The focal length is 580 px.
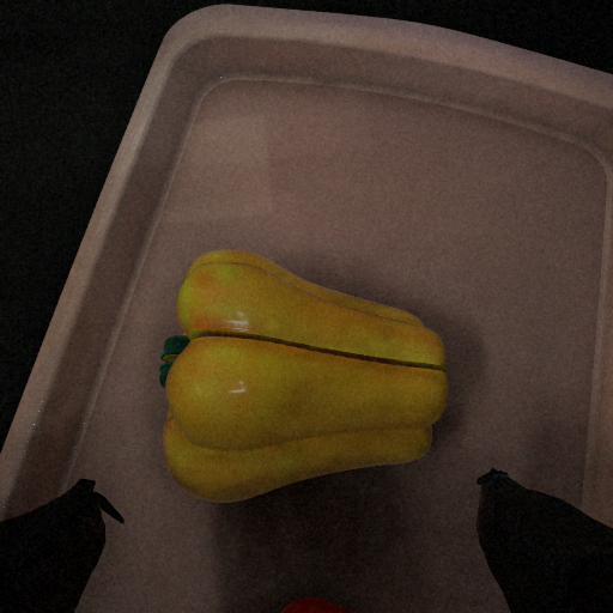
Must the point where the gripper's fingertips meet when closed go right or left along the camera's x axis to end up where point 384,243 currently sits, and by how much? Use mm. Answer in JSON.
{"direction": "right", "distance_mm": 23}

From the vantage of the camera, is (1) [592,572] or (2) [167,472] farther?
(2) [167,472]

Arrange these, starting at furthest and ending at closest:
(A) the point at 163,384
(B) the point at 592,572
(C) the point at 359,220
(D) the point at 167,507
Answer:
(C) the point at 359,220 → (D) the point at 167,507 → (A) the point at 163,384 → (B) the point at 592,572

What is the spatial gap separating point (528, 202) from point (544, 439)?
0.217 ft

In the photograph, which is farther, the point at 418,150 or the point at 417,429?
the point at 418,150

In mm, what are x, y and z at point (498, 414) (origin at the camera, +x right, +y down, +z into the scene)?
(49, 27, 148)

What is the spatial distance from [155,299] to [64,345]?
1.03 inches

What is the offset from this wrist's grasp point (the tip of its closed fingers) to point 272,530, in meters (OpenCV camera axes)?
(-0.007, 0.020, 0.035)

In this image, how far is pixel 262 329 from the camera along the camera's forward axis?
0.106 metres

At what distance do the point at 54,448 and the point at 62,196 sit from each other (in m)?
0.073

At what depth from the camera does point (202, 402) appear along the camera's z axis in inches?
3.91

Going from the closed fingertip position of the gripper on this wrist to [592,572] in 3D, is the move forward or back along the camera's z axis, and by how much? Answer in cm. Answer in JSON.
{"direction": "back", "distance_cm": 3.3}

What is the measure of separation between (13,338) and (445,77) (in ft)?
0.468

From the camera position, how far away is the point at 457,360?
153 millimetres

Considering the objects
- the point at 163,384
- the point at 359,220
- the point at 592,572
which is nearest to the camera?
the point at 592,572

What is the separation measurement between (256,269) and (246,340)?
0.015 meters

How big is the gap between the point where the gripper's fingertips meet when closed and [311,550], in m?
0.041

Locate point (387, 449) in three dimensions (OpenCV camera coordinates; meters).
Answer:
(0.016, 0.029, 0.119)

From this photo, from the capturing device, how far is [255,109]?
0.177m

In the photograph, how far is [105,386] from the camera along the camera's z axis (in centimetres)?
15.1

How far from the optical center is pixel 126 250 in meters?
0.158

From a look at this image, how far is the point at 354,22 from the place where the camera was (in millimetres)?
174

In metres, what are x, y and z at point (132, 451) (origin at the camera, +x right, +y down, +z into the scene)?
(-0.044, 0.036, 0.146)

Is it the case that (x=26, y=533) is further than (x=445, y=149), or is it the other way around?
(x=445, y=149)

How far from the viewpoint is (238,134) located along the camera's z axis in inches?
6.85

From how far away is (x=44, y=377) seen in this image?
141 millimetres

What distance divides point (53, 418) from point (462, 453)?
101mm
